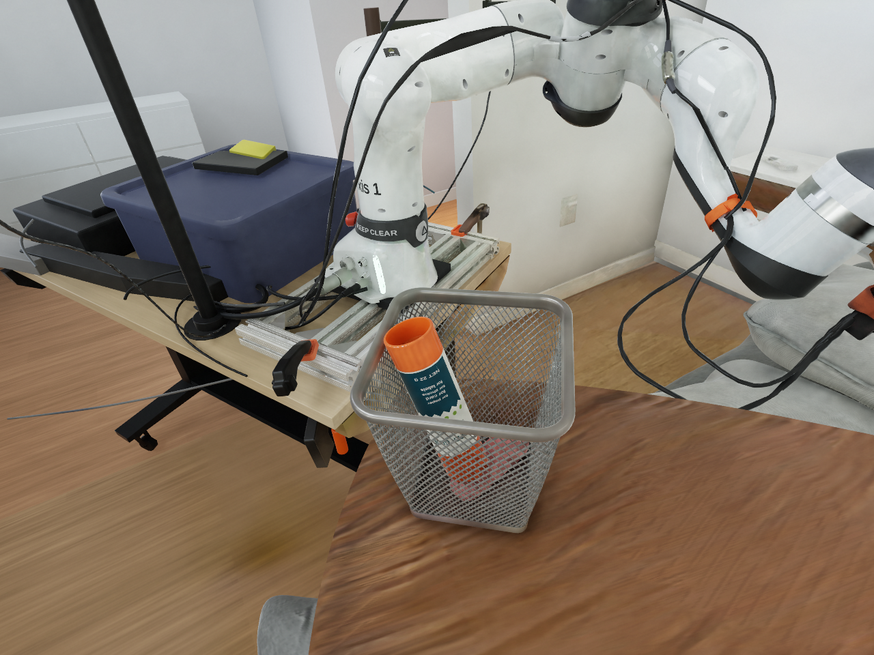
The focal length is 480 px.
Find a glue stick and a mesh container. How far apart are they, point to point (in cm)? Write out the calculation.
Glue stick: at (431, 388), depth ≈ 24.8 cm
Mesh container: at (557, 412), depth ≈ 23.1 cm
Difference across the image ≈ 6.1 cm
Depth difference = 24.8 - 23.1 = 1.7 cm
Distance = √(difference across the image² + depth difference²) = √(6.1² + 1.7²) = 6.3 cm
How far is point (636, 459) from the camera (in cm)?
30.7
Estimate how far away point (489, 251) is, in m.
1.040
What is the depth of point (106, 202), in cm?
101.2
